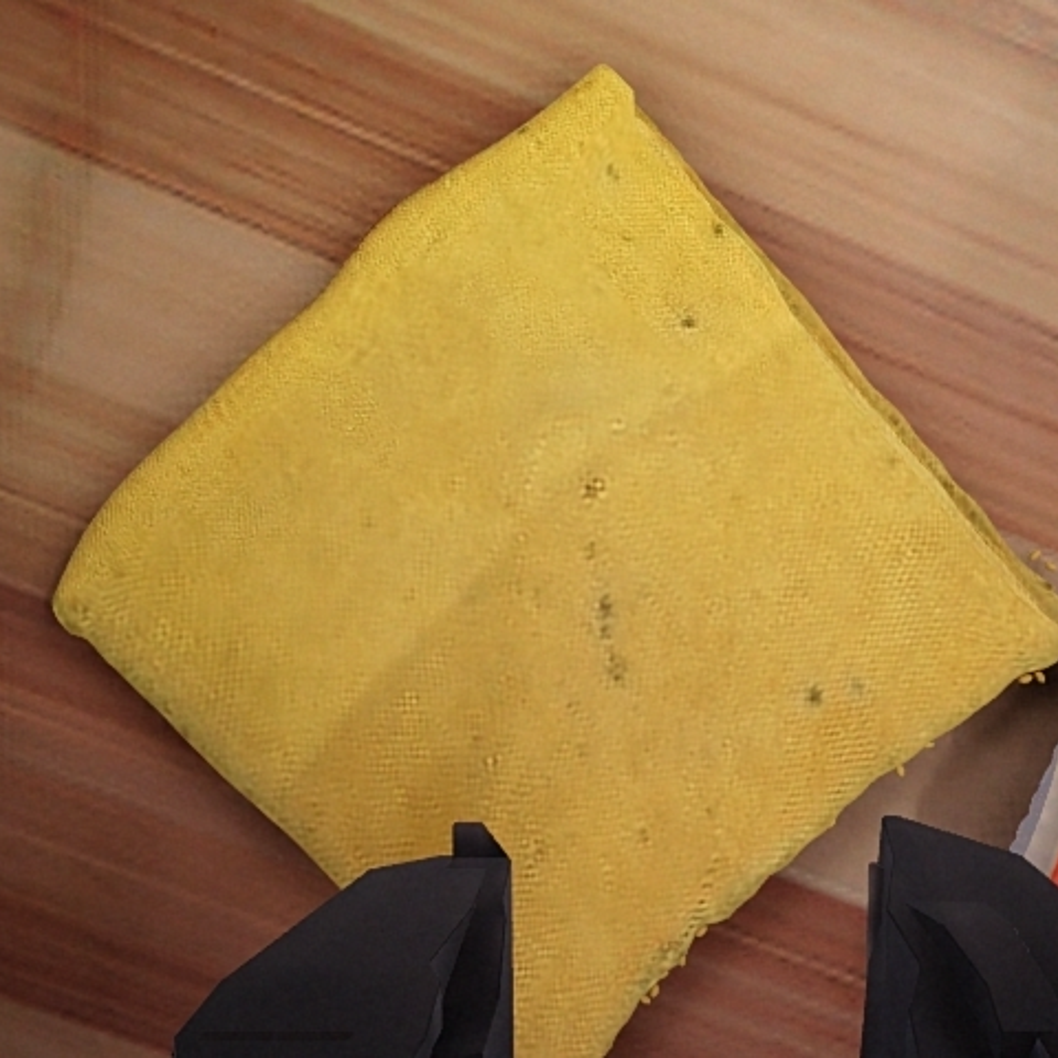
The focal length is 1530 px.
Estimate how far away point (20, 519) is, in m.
0.214
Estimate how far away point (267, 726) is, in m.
0.207
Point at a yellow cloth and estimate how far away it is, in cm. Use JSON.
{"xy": [574, 463], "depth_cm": 20.2}
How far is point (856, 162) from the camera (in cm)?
21.0
